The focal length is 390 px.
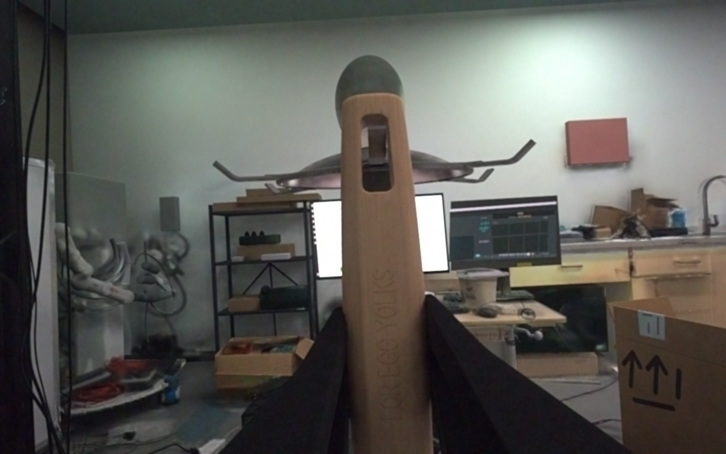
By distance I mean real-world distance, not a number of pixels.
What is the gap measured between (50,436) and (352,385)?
1.19 meters

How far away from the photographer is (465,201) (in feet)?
6.16

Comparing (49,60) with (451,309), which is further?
(451,309)

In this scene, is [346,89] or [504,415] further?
[346,89]

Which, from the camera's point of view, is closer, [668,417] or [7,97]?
[7,97]

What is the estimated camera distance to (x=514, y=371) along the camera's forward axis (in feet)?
0.23

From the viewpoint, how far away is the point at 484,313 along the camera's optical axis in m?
1.51

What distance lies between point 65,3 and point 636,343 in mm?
2045

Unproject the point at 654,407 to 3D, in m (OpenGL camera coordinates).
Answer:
(1.049, -0.649, -1.415)

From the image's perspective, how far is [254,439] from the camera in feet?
0.20

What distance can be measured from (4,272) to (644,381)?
189.7 cm

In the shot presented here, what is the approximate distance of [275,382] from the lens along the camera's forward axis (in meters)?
1.65

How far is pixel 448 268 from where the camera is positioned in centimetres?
175.0

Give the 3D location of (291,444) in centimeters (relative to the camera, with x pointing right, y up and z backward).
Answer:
(-1.1, -3.3, -5.9)

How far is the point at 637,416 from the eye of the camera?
4.863 ft

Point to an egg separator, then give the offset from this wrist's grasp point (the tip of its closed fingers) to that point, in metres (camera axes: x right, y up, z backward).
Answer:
(399,314), offset (0.003, 0.003, 0.013)

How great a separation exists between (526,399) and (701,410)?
1695 mm

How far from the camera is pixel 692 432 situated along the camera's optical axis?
1294 millimetres
